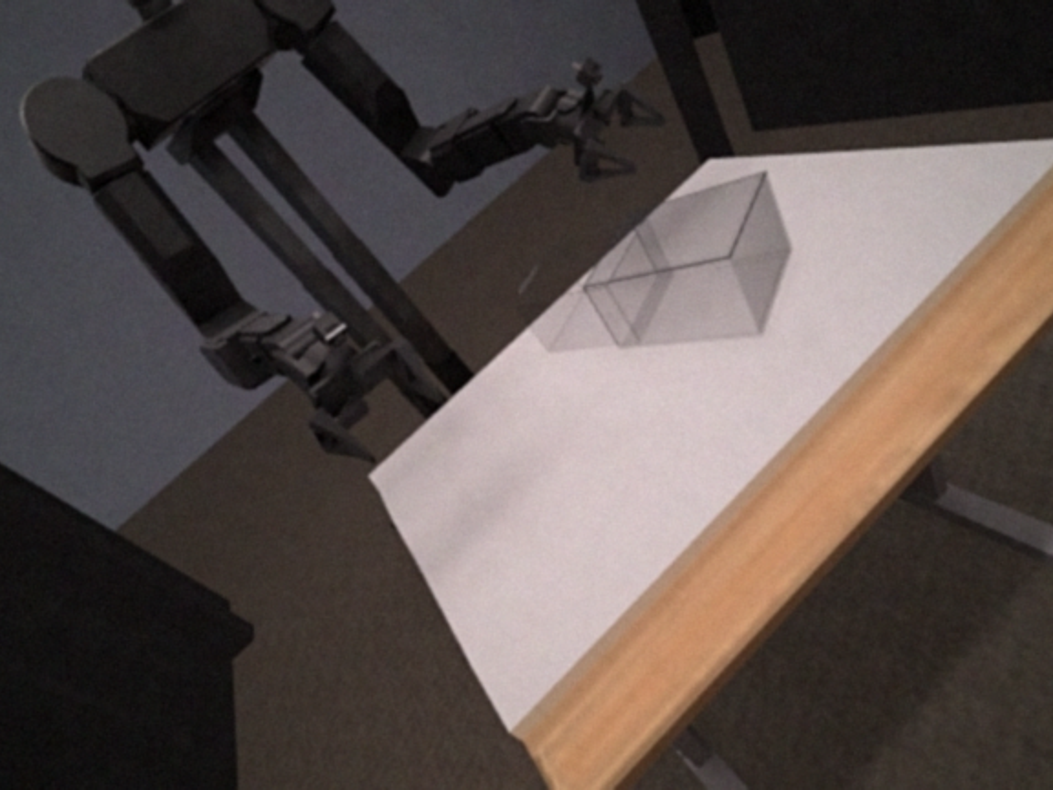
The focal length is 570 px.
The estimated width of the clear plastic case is 9.5 inches.
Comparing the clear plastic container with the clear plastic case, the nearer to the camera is the clear plastic case.
